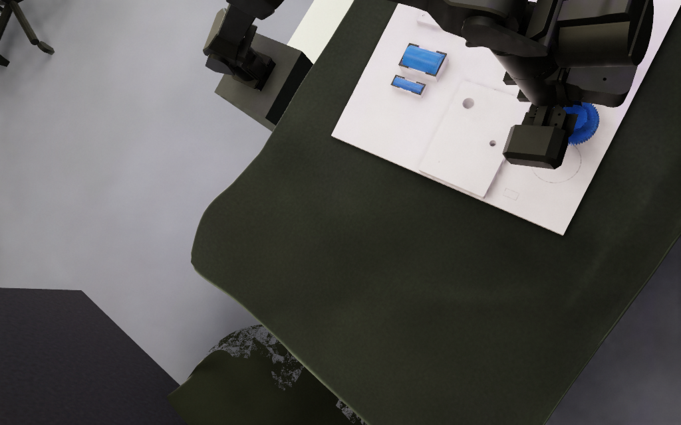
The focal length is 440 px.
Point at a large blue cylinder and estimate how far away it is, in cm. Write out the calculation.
Location: (411, 56)
Endpoints: (403, 54), (439, 65)
Span in pixels = √((439 - 403)² + (65 - 54)²) = 38 px
Physical span ≈ 6.0 cm
Depth = focal length × physical span / span in pixels = 440 × 6.0 / 38 = 69.5 cm
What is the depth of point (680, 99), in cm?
57.0
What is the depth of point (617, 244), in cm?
56.9
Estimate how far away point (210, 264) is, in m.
0.801
